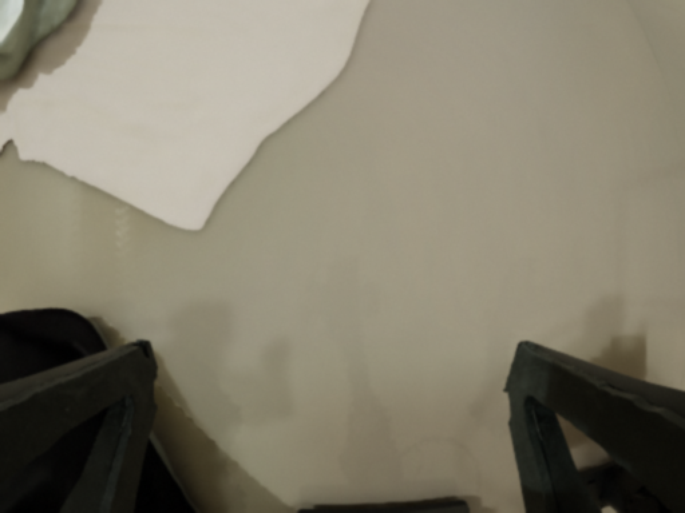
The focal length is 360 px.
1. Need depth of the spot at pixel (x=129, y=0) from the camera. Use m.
0.374
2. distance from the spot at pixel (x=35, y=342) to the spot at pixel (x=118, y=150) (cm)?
24.2
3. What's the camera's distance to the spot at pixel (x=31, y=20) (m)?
0.322
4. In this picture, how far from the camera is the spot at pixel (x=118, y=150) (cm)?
36.1
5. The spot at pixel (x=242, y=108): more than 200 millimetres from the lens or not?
Yep.
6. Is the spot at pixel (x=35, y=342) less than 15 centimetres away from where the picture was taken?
Nope.
